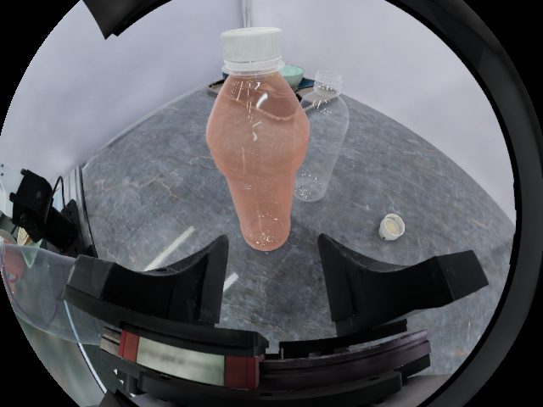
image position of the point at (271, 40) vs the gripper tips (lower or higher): Higher.
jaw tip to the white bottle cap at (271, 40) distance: 0.125 m.
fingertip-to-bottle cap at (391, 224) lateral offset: Right by 0.170 m.
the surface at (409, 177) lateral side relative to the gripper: Right.
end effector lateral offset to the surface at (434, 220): Right by 0.285 m.
